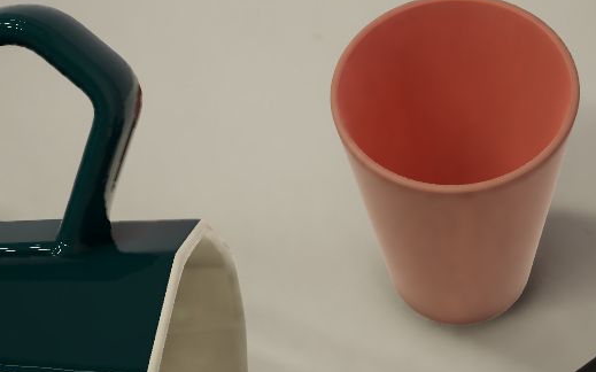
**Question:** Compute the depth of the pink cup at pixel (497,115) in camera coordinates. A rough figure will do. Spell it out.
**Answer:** Fifty-four centimetres.

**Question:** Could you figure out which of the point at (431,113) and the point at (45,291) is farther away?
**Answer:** The point at (431,113).

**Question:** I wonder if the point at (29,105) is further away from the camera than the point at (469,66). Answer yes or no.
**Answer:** Yes.

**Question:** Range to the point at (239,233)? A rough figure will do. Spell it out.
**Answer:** Sixty centimetres.

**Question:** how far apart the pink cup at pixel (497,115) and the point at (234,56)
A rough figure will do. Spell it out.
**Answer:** Seventeen centimetres.

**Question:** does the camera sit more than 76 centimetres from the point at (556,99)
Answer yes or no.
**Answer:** No.

